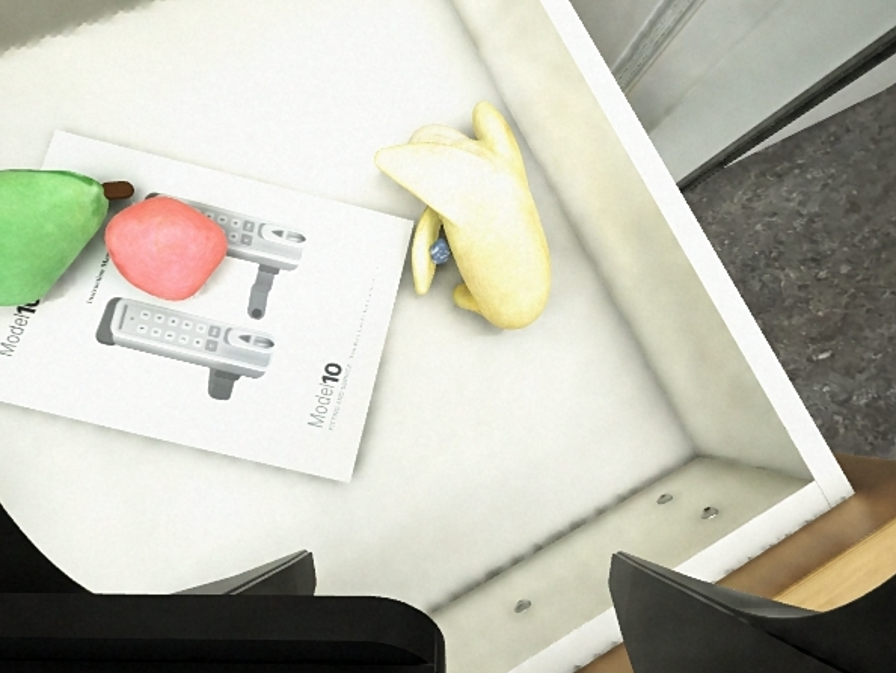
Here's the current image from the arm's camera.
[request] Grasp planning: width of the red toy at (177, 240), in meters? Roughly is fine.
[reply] approximately 0.05 m
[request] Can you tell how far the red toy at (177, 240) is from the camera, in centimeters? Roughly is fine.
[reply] approximately 29 cm
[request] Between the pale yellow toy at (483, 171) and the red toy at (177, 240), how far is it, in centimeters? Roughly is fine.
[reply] approximately 16 cm
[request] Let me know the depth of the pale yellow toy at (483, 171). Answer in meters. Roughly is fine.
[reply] approximately 0.31 m
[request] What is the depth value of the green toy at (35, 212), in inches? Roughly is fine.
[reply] approximately 11 in
